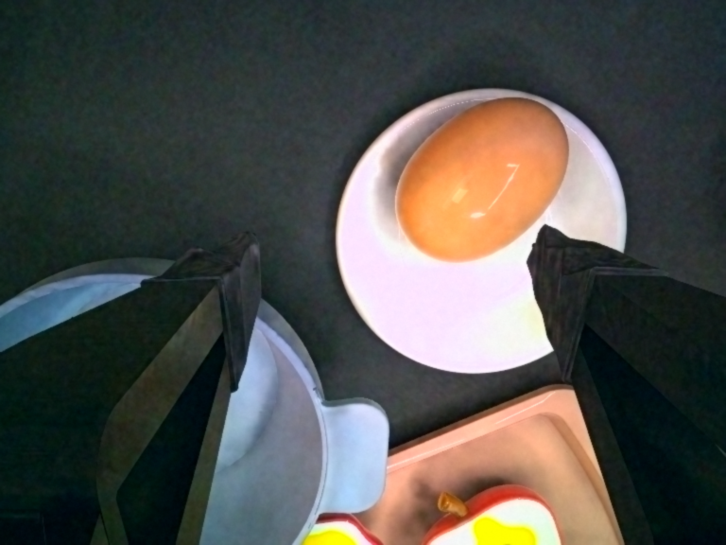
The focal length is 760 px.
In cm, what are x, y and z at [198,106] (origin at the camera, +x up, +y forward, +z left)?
(5.5, 25.1, 5.5)

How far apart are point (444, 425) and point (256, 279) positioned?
6.54 inches

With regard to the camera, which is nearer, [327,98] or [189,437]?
[189,437]

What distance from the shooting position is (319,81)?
0.824ft

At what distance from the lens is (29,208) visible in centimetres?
25.8

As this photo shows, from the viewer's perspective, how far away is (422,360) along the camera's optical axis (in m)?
0.269

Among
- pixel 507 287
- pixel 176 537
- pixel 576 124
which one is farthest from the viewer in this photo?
pixel 507 287

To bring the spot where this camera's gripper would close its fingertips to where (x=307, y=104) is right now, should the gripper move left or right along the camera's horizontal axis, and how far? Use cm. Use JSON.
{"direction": "left", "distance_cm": 2.5}

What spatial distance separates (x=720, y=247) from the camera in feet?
0.906

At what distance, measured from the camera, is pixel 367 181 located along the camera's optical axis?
25.1cm

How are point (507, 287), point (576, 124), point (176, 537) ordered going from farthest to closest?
1. point (507, 287)
2. point (576, 124)
3. point (176, 537)

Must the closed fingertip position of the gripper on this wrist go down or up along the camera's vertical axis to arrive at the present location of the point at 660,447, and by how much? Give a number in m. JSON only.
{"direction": "down", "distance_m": 0.033}

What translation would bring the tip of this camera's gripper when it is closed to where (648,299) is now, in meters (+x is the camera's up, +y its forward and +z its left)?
(-0.010, -0.041, -0.035)

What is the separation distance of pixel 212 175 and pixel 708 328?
19.2cm

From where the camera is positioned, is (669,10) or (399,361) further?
(399,361)

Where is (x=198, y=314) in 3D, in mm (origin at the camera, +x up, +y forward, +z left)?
(-6, 109, 24)

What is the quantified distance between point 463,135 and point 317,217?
6.6 cm

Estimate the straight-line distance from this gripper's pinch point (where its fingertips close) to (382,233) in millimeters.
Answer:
112

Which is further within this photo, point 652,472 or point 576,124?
point 576,124

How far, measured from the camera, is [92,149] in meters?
0.254

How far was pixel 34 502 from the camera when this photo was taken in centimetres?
7.5

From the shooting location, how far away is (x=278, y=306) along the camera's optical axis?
0.274 m

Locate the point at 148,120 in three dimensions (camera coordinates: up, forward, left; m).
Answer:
(0.051, 0.252, 0.071)

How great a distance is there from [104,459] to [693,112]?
243 mm

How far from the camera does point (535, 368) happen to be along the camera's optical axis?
0.286 meters

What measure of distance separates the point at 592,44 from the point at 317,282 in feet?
0.407

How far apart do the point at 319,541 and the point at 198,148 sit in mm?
146
